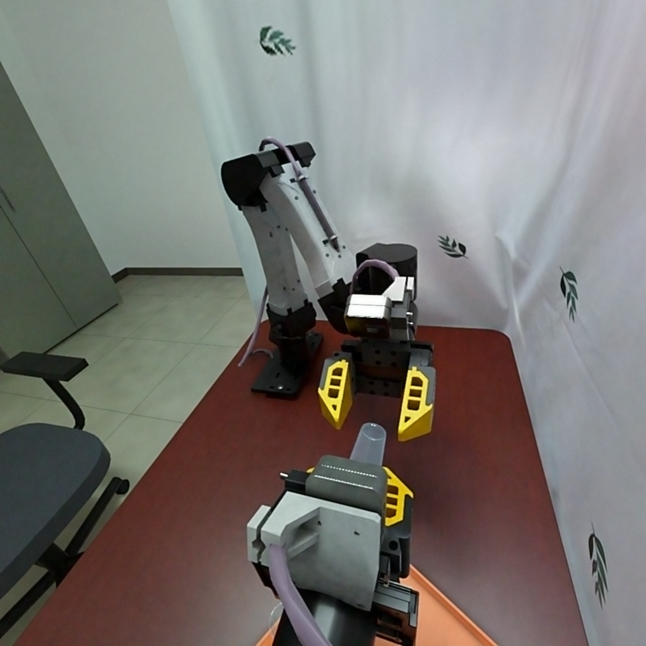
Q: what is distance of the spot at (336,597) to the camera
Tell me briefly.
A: Depth: 19.2 cm.
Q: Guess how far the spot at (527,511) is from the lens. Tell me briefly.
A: 43.6 cm.
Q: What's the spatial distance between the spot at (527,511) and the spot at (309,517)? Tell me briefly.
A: Roughly 40.6 cm.
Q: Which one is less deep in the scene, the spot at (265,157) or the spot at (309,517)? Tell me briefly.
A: I'd say the spot at (309,517).
